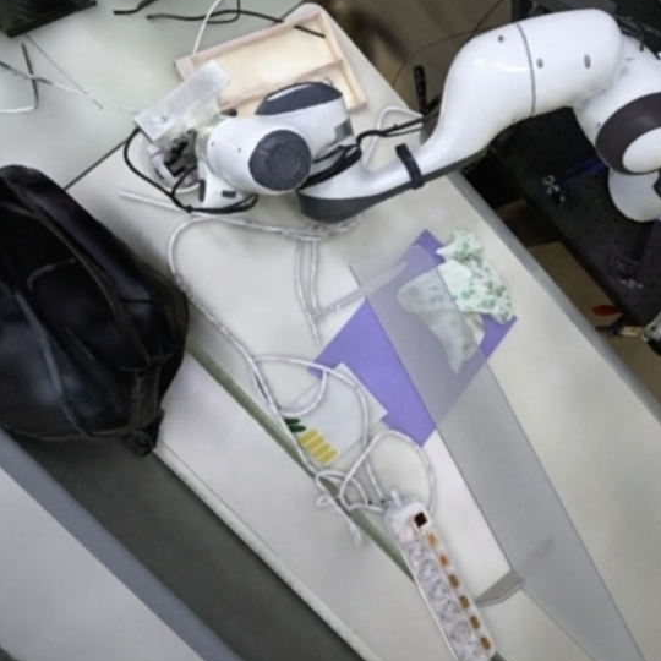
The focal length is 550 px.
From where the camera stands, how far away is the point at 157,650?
934mm

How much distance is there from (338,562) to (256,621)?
320 mm

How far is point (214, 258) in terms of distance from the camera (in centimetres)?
94.1

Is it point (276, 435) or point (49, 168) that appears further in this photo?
point (276, 435)

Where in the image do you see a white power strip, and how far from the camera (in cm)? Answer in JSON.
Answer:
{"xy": [427, 555], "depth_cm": 100.1}

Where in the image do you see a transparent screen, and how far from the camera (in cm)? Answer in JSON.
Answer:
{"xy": [569, 597], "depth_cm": 82.7}

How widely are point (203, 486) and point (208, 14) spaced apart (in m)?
0.819

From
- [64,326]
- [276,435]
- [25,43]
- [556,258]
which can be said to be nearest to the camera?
[64,326]

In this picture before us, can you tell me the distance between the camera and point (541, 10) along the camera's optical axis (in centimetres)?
78.2

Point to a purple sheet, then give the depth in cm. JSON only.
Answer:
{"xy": [405, 415], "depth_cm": 102.8}

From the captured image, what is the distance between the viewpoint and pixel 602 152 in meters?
0.639

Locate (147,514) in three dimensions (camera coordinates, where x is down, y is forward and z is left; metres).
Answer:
(0.215, 0.673, 0.216)

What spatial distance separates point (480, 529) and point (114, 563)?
73.4 centimetres

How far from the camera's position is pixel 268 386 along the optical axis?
96.8 centimetres

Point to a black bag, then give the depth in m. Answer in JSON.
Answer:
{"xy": [36, 336], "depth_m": 0.466}

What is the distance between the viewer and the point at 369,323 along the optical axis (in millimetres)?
1008

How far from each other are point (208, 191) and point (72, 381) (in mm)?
322

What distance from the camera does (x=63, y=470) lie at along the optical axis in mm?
559

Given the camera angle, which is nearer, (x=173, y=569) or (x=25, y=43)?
(x=173, y=569)

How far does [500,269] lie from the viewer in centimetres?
107.3

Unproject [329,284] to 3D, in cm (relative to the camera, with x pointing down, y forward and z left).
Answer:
(-8.5, 99.1, 0.1)
